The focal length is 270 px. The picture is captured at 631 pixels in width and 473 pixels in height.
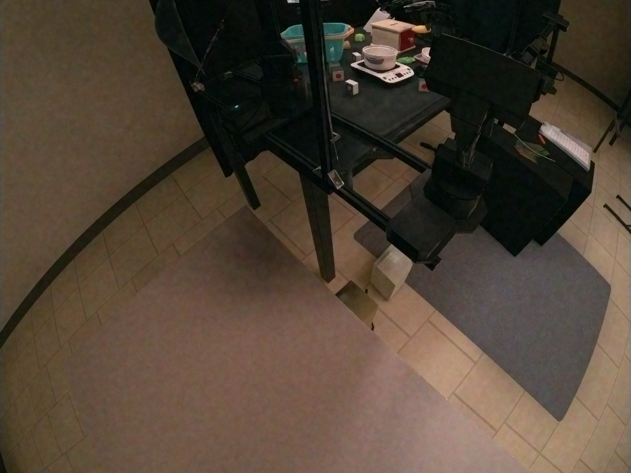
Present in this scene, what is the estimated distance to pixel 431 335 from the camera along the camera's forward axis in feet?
3.491

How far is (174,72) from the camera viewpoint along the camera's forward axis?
1.344m

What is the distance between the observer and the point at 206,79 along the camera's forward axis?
90.0cm

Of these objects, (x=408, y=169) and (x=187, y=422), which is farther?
(x=408, y=169)

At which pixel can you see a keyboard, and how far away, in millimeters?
(583, 159), 844 millimeters

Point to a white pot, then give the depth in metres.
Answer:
(385,53), 0.779 metres

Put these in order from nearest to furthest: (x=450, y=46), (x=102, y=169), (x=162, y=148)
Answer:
(x=450, y=46)
(x=102, y=169)
(x=162, y=148)

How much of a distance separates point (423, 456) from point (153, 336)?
0.537 m

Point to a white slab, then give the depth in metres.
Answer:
(404,72), 0.756 metres

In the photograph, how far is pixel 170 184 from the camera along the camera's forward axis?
1.739 m

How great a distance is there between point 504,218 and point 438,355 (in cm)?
73.7

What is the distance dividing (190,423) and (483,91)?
1.961ft

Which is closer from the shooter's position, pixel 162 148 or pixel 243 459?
pixel 243 459

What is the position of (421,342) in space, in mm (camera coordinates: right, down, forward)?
(456, 456, 1057)

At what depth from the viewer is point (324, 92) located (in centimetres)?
37.6

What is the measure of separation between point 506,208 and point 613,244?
1217 mm

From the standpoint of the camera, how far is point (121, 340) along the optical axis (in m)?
0.452

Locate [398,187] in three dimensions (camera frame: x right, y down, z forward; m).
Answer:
(0.480, -0.282, 1.503)

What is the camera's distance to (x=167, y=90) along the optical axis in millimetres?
1394

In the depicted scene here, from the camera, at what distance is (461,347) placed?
1014 mm
